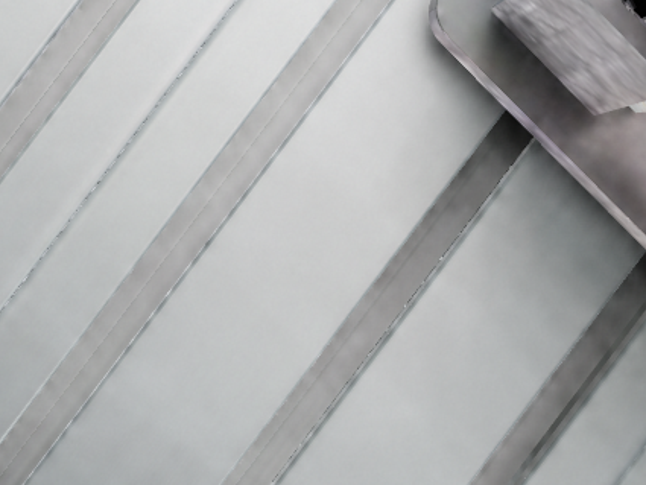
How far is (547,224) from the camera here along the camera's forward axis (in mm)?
292

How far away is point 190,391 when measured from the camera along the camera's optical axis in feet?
0.921

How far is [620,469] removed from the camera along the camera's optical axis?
294mm

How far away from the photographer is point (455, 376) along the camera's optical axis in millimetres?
289

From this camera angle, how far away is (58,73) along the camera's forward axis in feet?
0.948

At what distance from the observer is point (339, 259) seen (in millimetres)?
285

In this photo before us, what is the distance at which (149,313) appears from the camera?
292mm

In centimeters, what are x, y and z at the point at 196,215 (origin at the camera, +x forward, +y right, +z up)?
(29.3, -2.6, 0.6)

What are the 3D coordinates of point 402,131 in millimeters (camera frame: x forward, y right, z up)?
(287, 15, 22)

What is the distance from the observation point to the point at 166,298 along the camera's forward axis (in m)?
0.280

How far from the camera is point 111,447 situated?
0.913ft

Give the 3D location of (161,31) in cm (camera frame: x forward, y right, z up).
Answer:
(28.0, -3.2, 4.1)
